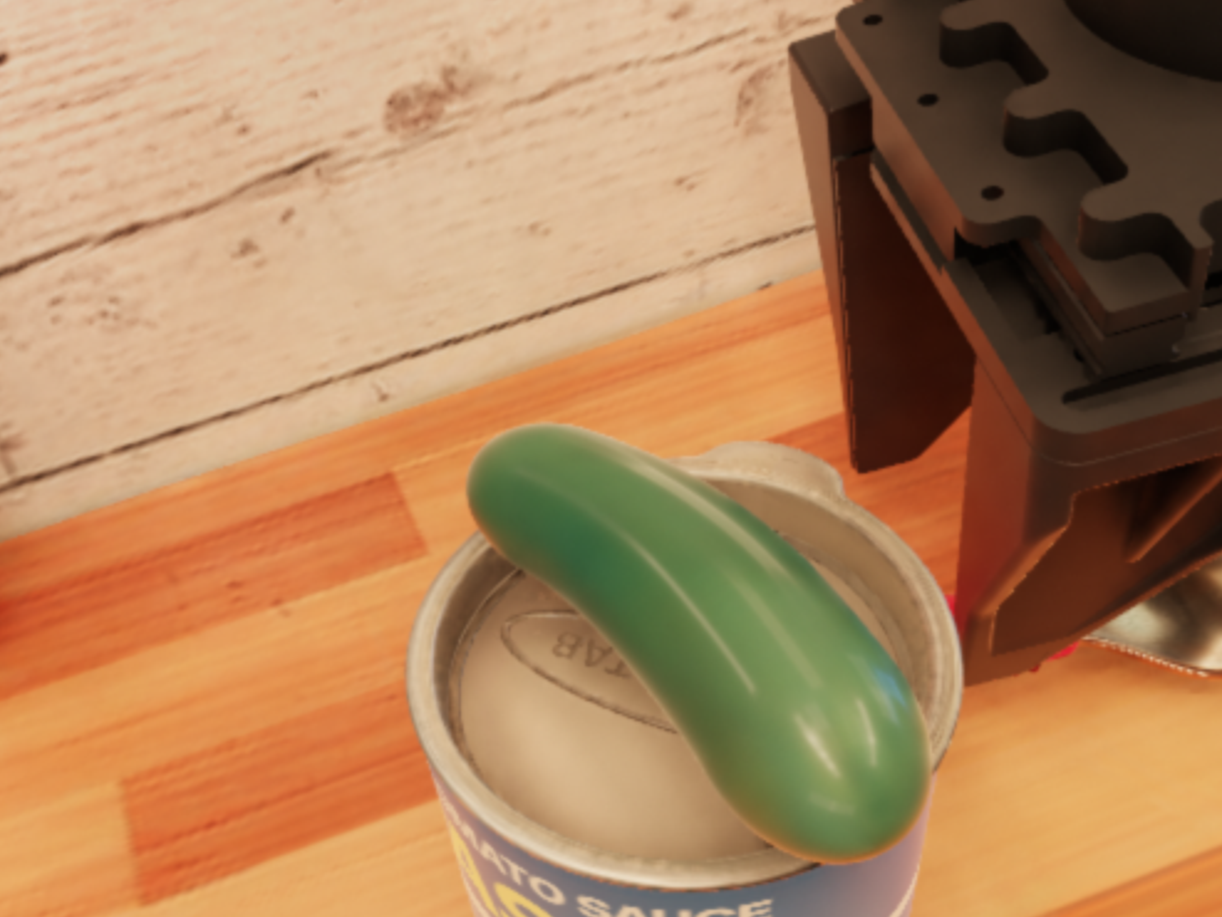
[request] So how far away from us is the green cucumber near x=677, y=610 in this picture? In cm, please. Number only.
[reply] 14.3
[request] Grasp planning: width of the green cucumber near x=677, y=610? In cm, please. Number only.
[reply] 2.1
